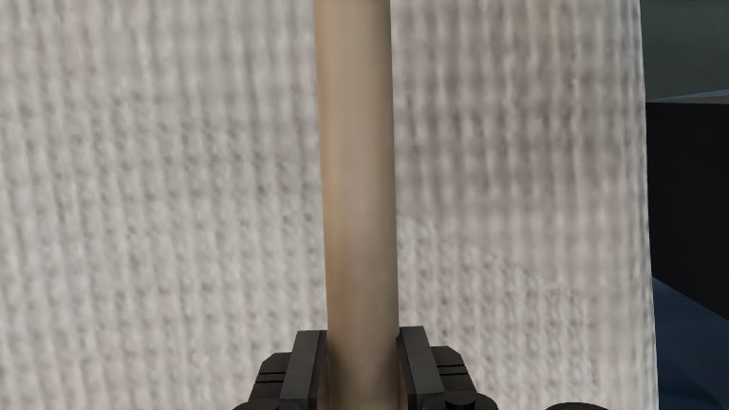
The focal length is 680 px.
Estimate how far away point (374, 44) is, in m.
0.132
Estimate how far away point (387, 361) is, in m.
0.143
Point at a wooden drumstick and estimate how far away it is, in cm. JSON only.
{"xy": [361, 165], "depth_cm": 13.4}
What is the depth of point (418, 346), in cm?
13.9
